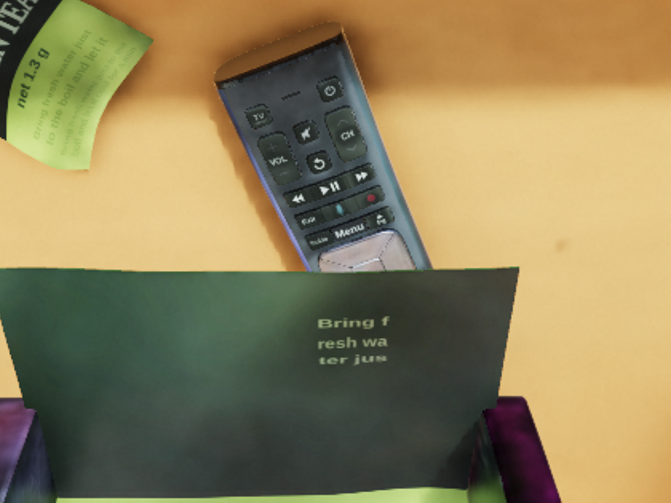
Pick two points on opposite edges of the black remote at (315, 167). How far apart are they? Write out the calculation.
Real size ≈ 4.8 cm
Endpoints: (263, 187), (383, 142)
Size in the image = √((383 - 263)² + (187 - 142)²) = 128 px
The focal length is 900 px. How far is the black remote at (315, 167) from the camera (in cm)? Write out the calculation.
Distance from the camera = focal length · real size / size in the image = 900 · 4.8 / 128 = 33.8 cm
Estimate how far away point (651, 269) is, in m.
0.393
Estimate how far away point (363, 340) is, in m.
0.120
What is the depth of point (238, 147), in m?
0.357
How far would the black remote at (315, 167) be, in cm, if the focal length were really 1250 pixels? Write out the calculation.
Distance from the camera = focal length · real size / size in the image = 1250 · 4.8 / 128 = 46.9 cm
